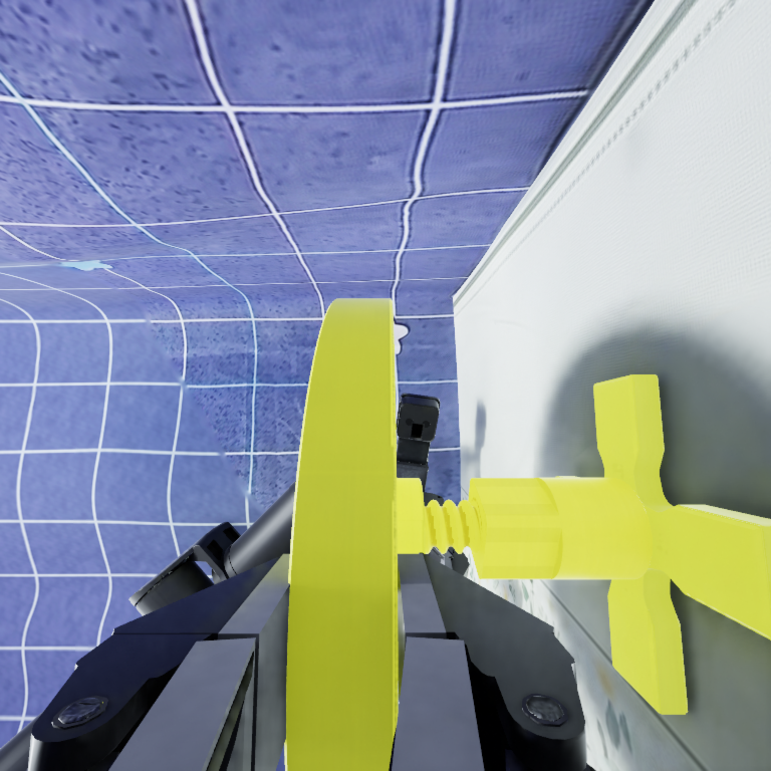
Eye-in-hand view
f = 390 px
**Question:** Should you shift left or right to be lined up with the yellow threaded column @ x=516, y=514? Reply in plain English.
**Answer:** To grasp the yellow threaded column @ x=516, y=514, the jaws have to slide right.

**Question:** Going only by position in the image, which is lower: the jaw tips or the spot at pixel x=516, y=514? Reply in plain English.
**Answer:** The jaw tips are lower in the image.

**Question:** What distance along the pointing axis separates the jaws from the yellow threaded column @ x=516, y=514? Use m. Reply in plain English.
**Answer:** To be level with the yellow threaded column @ x=516, y=514, the gripper must still advance 0.060 m.

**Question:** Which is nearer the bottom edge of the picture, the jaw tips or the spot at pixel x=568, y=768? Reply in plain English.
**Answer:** The spot at pixel x=568, y=768 is closer to the bottom edge than the jaw tips.

